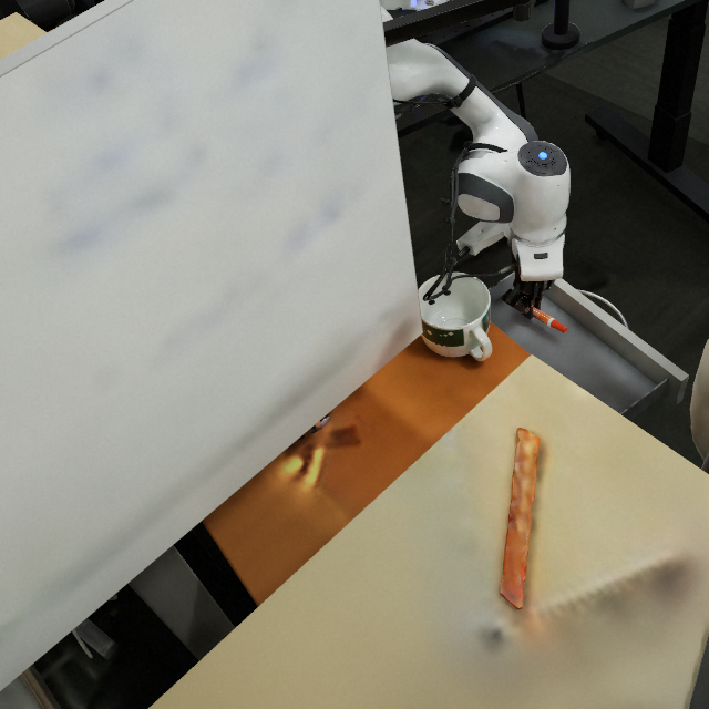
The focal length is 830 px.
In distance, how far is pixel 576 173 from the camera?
240.7 centimetres

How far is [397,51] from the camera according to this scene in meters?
1.141

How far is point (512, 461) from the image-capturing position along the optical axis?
963 millimetres

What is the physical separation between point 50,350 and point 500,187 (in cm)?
71.1

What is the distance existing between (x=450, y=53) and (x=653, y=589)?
1.016 meters

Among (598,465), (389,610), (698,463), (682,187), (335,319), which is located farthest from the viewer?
(682,187)

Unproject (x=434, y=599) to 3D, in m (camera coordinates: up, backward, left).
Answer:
(-0.258, -0.877, -0.085)

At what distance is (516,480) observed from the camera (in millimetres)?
941

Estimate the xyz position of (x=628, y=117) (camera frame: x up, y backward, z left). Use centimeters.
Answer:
(71.6, -252.1, -83.0)

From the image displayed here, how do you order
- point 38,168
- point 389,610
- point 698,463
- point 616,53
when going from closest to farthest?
point 38,168 < point 389,610 < point 698,463 < point 616,53

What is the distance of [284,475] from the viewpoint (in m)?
1.262

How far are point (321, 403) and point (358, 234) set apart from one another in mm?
259

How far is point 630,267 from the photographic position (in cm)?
216.1

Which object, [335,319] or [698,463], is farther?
[698,463]

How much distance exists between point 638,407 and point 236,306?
736 mm

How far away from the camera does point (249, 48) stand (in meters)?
0.721

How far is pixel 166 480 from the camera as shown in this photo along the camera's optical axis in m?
0.975

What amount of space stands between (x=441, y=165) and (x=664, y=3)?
42.60 inches

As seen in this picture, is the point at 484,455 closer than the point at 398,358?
Yes

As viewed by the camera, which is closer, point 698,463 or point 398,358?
point 398,358

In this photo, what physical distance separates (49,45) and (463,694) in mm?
679

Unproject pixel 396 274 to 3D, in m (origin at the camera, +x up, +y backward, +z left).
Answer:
(0.103, -1.070, -0.053)

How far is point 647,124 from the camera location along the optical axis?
248.9 centimetres
